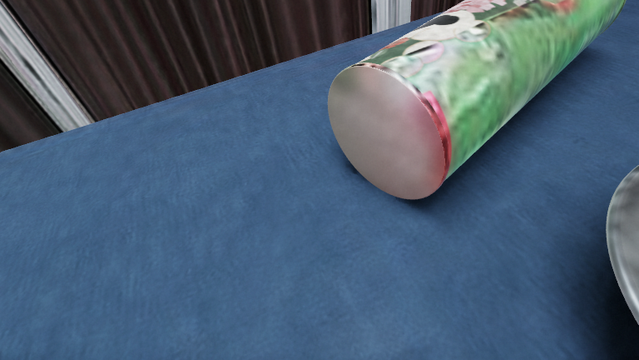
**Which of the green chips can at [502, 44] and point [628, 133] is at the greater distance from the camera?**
That's point [628, 133].

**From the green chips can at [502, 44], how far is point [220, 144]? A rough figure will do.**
I'd say 7 inches.

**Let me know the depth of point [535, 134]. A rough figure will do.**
7 inches from the camera.

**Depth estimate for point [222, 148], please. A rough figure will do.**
The camera is 9 inches from point [222, 148].

